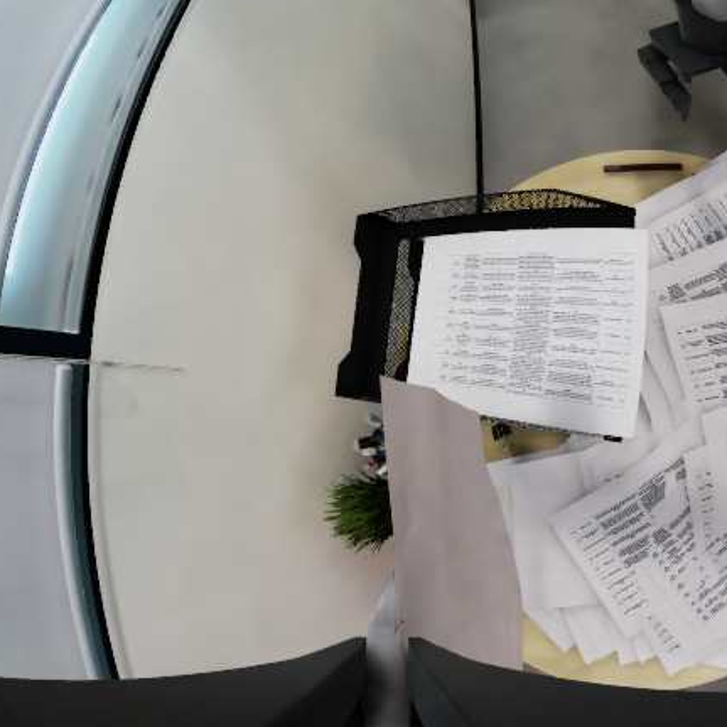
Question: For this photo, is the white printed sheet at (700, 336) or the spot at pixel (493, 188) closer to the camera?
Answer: The white printed sheet at (700, 336) is closer to the camera.

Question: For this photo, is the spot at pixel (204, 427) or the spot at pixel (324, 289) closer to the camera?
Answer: The spot at pixel (204, 427) is closer to the camera.

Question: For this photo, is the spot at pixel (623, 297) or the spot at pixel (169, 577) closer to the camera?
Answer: The spot at pixel (623, 297) is closer to the camera.

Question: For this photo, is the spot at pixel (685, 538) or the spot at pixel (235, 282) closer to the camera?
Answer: The spot at pixel (685, 538) is closer to the camera.

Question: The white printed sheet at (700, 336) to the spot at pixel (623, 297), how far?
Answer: About 141 mm apart.

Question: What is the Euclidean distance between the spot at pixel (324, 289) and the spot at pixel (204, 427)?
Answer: 297 mm or so.

